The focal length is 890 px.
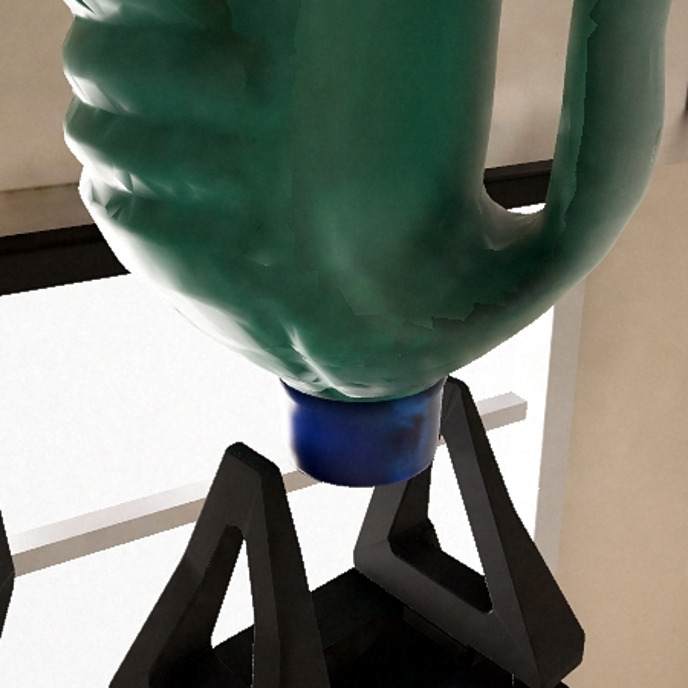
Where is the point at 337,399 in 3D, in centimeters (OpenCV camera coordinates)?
(-0.1, 1.0, 16.4)

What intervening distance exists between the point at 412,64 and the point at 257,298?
40mm

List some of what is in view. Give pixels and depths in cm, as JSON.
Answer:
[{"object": "blue bottle cap", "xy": [334, 438], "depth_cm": 16.8}]

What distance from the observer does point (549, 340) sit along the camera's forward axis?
65.5 cm

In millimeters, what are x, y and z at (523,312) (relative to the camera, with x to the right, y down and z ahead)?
(29, -5, 140)

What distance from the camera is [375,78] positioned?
0.120 meters

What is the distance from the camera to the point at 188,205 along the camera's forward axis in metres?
0.123

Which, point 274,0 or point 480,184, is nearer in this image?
point 274,0

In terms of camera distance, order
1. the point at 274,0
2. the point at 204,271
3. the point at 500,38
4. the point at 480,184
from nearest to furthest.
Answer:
1. the point at 274,0
2. the point at 204,271
3. the point at 480,184
4. the point at 500,38

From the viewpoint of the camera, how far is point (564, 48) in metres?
0.563

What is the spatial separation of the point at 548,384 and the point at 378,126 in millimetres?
569

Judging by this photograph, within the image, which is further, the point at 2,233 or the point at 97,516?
the point at 97,516

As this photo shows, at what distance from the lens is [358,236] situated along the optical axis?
128mm

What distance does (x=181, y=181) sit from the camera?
0.391 feet

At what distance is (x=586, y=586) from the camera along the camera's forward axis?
2.626ft

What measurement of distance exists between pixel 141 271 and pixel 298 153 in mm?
37

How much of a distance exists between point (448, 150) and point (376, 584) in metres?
0.152

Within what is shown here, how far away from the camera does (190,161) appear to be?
11.7 centimetres
